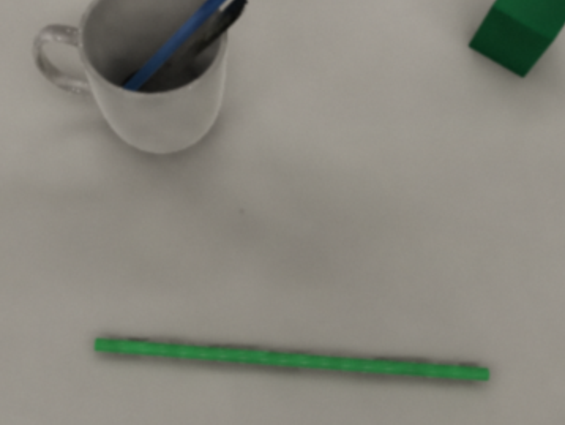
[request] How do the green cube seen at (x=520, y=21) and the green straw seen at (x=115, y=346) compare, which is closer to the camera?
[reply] the green straw
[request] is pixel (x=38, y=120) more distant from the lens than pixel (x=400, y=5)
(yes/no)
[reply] no
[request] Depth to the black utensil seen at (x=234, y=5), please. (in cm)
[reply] approx. 36.8 centimeters
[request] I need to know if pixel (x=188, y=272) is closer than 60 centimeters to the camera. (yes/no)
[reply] yes
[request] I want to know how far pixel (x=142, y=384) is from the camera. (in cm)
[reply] approx. 39.4 centimeters
